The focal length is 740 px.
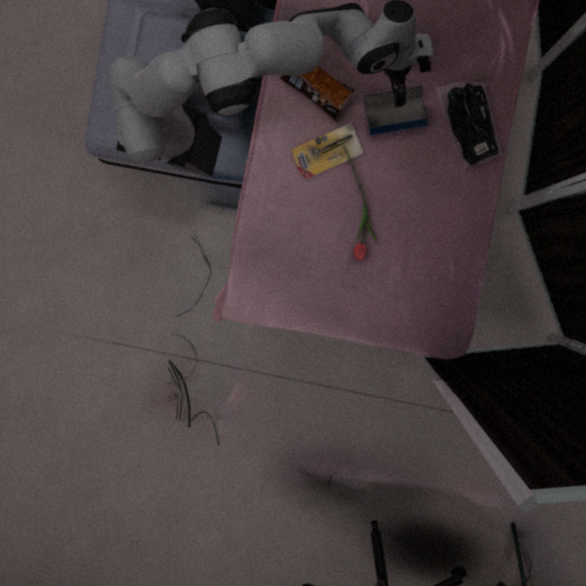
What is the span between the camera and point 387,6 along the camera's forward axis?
1703 millimetres

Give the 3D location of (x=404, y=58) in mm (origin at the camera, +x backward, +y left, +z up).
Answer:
(-1807, -272, 573)

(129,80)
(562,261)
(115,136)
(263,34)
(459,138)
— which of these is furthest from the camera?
(115,136)

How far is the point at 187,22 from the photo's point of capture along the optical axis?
2.107 m

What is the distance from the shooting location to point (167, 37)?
6.927 ft

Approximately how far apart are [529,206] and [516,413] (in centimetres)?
101.2

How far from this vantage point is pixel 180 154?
2128 millimetres

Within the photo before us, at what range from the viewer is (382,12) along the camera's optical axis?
1703 millimetres

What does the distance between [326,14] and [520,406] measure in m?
1.022

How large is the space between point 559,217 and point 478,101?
44.9 cm

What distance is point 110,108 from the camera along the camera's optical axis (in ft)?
8.376

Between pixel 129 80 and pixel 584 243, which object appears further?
pixel 584 243

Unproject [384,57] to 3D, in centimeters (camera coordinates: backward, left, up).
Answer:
(-172.7, -21.2, 55.0)

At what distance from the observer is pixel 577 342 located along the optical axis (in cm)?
250.4

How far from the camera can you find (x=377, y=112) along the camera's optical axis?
2.104 metres

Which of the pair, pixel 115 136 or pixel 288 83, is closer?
pixel 288 83

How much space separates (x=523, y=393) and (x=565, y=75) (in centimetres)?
106.5
